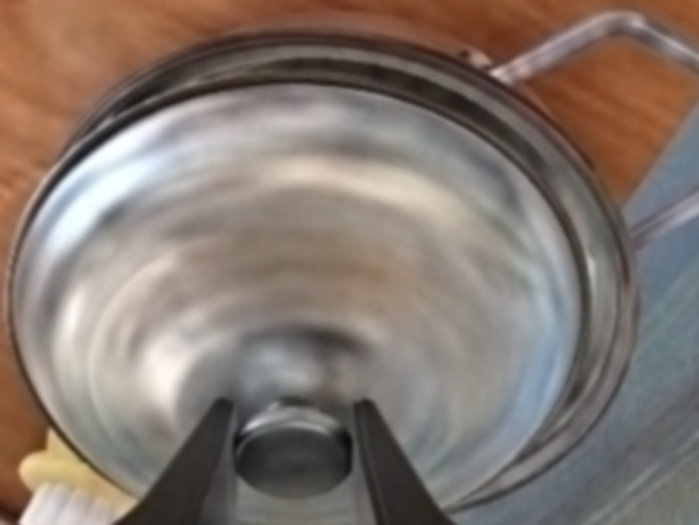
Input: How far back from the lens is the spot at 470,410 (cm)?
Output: About 10.8 centimetres.
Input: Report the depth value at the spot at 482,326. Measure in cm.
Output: About 10.0 centimetres.
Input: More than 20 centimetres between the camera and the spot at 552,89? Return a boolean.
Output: False
